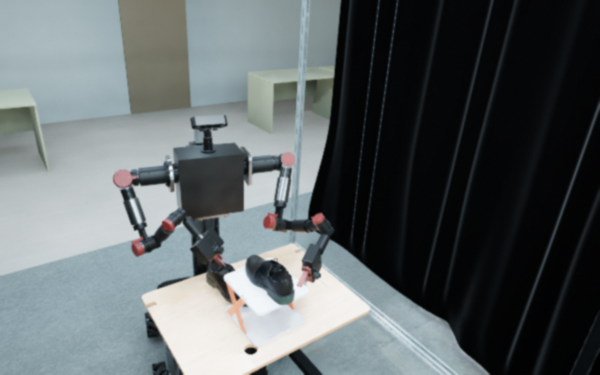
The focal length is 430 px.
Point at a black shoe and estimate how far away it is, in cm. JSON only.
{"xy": [255, 270], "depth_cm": 165.5}
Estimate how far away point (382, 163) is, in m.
2.892
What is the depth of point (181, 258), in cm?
330.7
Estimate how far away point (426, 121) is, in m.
2.512
